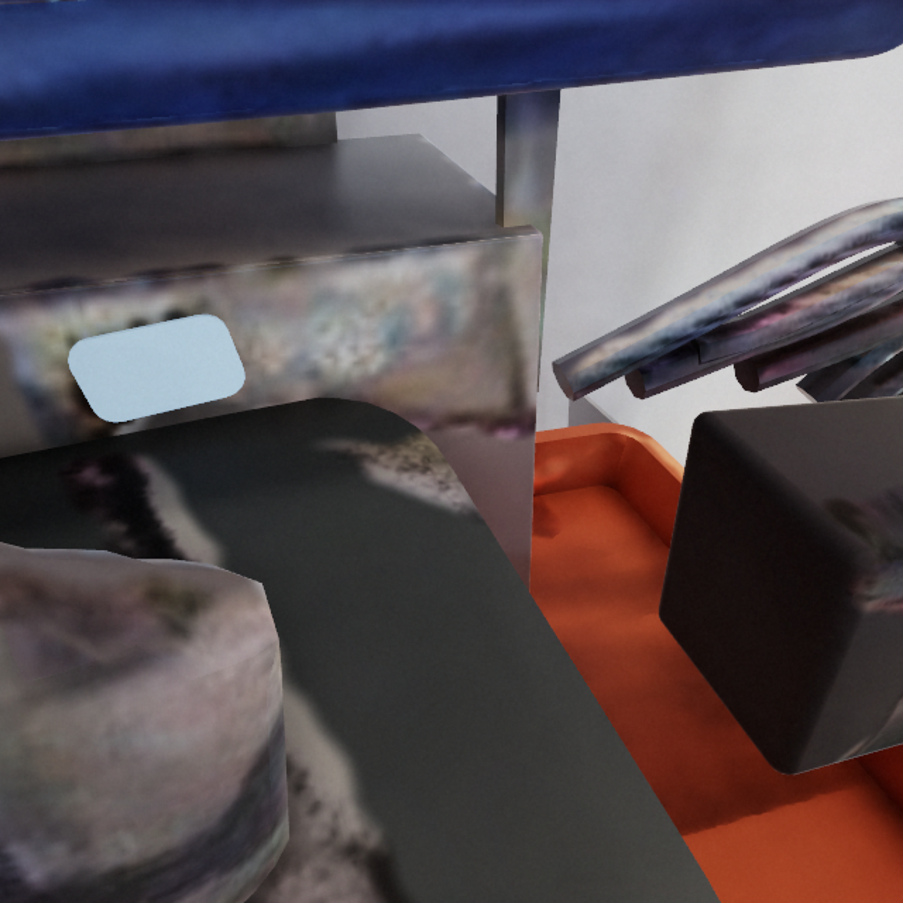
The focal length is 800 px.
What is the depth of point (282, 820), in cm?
11.1
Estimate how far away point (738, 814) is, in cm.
24.0
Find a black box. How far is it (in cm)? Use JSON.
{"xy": [811, 645], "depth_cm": 17.8}
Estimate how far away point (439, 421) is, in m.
0.201
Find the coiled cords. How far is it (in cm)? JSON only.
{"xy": [820, 337], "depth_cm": 22.8}
